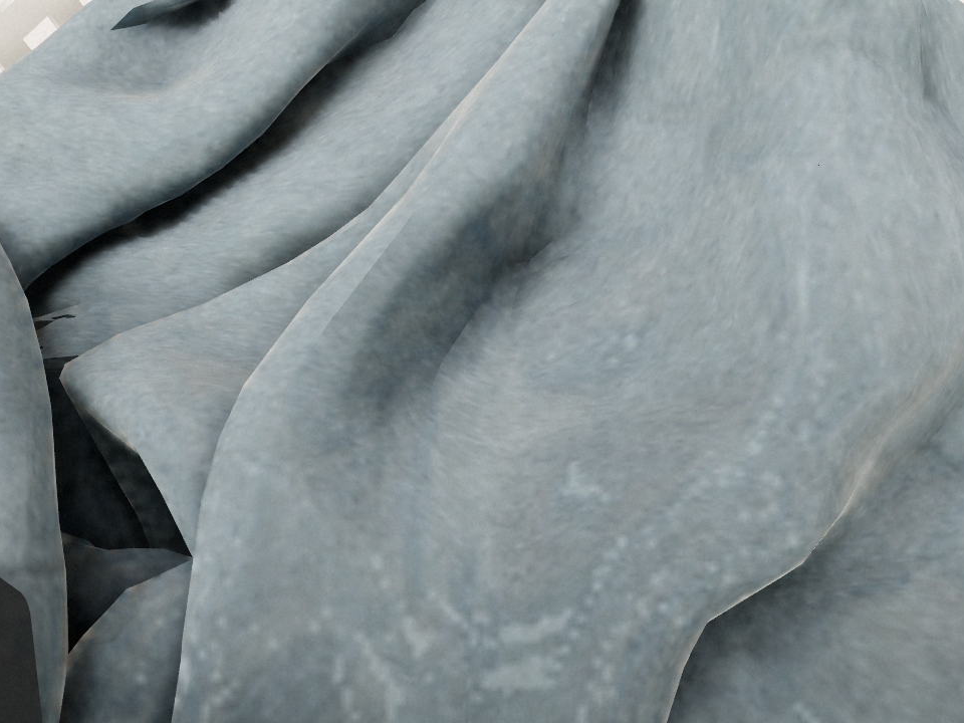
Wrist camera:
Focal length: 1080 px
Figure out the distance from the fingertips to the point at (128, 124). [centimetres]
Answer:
About 11.1 cm.
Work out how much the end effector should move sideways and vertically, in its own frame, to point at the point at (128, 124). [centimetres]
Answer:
6.1 cm left, 3.8 cm up.
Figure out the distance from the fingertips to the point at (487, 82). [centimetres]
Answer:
About 9.0 cm.
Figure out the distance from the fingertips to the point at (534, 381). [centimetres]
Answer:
About 5.6 cm.
